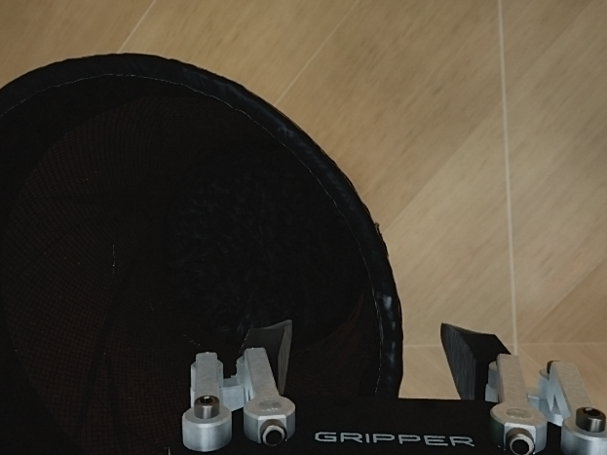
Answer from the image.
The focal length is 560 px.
(1) Give me the range from the camera to point x=249, y=37. (in cm) Number only.
Solution: 47.6
(2) I want to know how far point x=568, y=77 is from the camera. (in cm) Number only.
Solution: 43.4
(3) For point x=387, y=273 and point x=269, y=249, which is farther from the camera?
Solution: point x=269, y=249
(4) Of point x=582, y=385 and point x=479, y=109, which is a longer way from the camera?
Solution: point x=479, y=109
(5) What is the distance between point x=568, y=77 and point x=479, y=109, measured point to point? (in cm) Number only.
Solution: 6.9
(6) i need the depth for point x=578, y=239
(in cm) Number only.
Solution: 44.7
(7) I'm wondering how far point x=578, y=239 is from point x=582, y=385. (in cm) Number only.
Solution: 35.2
